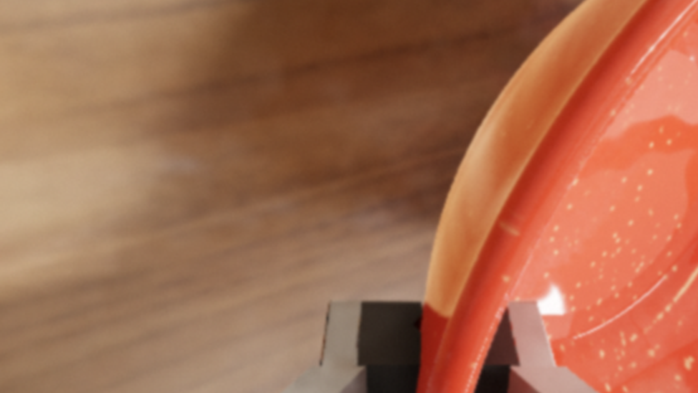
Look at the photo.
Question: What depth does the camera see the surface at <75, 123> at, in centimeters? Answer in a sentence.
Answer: The surface at <75, 123> appears at a camera distance of 12.9 centimeters.

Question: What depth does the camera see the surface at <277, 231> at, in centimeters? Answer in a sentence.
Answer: The surface at <277, 231> appears at a camera distance of 15.8 centimeters.

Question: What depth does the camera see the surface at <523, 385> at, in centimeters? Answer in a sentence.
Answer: The surface at <523, 385> appears at a camera distance of 9.5 centimeters.

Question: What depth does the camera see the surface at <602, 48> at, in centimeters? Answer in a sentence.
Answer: The surface at <602, 48> appears at a camera distance of 7.6 centimeters.

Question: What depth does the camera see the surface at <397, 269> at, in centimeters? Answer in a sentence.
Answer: The surface at <397, 269> appears at a camera distance of 17.9 centimeters.

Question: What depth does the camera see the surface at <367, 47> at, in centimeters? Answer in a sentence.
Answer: The surface at <367, 47> appears at a camera distance of 14.9 centimeters.

